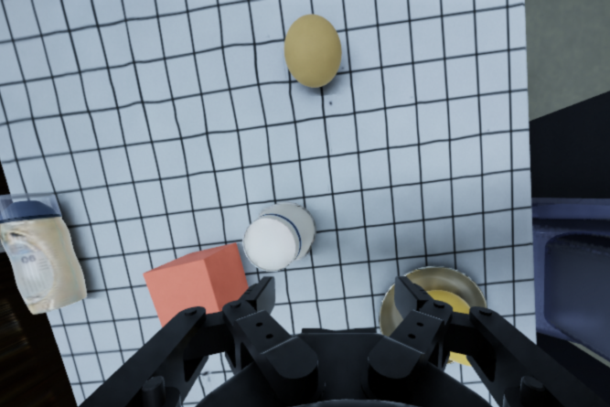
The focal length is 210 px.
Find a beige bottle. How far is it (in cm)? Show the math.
Location: (42, 257)
Edges: (28, 216), (59, 309)
Size in the image = √((59 − 28)² + (309 − 216)²) = 98 px
Actual size ≈ 11.4 cm
Distance from the camera = focal length × actual size ÷ size in the image = 210 × 11.4 ÷ 98 = 24.4 cm
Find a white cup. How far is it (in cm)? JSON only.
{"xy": [283, 230], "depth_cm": 19.6}
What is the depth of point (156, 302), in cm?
21.5
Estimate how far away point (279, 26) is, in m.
0.25
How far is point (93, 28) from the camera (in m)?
0.25
